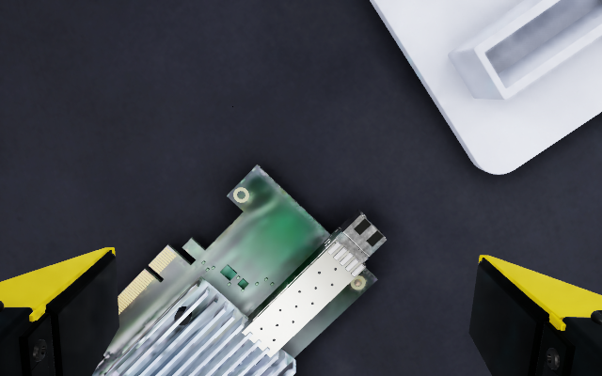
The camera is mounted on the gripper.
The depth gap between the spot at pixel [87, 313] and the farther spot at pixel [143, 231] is 96 mm.
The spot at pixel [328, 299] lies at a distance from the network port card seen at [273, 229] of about 32 mm.
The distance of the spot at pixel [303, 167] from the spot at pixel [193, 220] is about 46 mm.
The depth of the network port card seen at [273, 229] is 190 mm.
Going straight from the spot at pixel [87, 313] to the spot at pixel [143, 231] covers 99 mm.
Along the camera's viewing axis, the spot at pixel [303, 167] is 190 mm out.
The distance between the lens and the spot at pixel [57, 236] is 193 mm.
